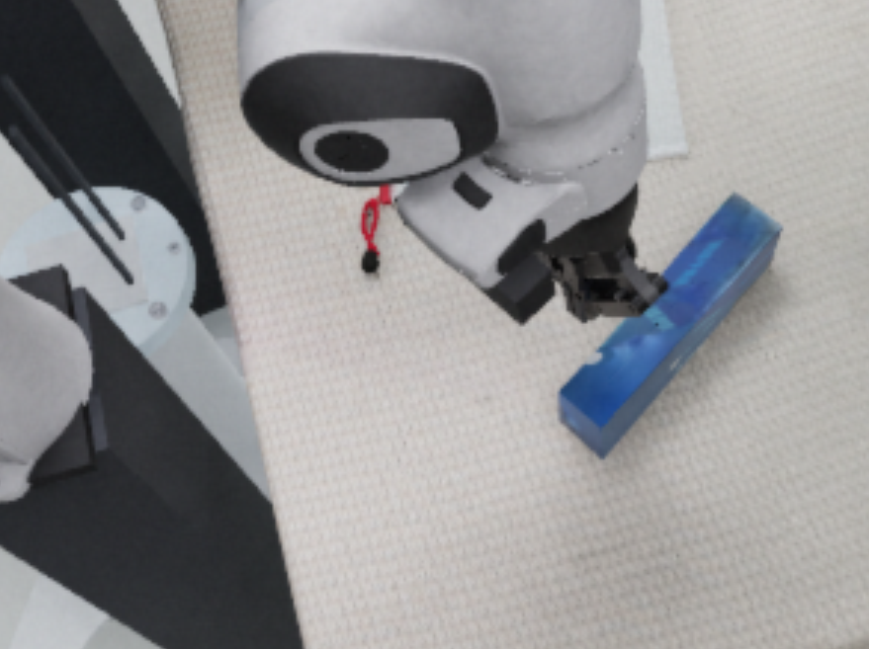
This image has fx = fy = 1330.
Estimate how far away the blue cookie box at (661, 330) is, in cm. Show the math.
Physical size ≈ 20.2 cm
Edges: (572, 435), (763, 213)
Size in pixels = √((763 − 572)² + (435 − 213)²) = 293 px
Depth = focal length × physical size / size in pixels = 1330 × 20.2 / 293 = 91.7 cm
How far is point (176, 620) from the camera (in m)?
1.354
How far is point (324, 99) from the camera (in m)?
0.550
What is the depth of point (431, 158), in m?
0.584
